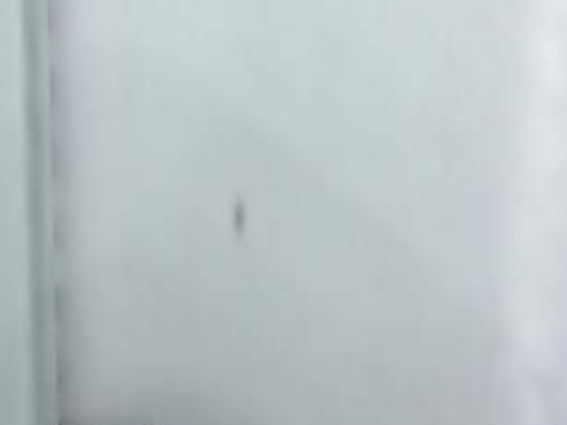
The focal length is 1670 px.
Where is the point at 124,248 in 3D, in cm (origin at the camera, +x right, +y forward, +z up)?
(-1.8, 18.6, -0.4)

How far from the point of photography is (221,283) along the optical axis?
18.2 centimetres

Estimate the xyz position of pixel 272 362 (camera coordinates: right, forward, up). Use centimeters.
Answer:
(-0.1, 18.2, -1.6)

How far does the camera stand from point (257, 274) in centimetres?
18.0

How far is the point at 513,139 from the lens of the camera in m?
0.17

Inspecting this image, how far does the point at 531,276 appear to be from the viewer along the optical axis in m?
0.17

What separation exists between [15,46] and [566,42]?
0.06 meters

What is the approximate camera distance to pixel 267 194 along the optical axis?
0.18m

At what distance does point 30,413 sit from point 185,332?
0.78 inches

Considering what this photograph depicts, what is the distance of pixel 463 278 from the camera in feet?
0.56

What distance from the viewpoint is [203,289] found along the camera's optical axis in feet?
0.60

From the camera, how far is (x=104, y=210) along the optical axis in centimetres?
18.5

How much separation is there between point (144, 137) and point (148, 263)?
0.01m

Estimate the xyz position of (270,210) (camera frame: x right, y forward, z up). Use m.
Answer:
(-0.001, 0.177, 0.000)

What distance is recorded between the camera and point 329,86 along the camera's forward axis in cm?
17.1
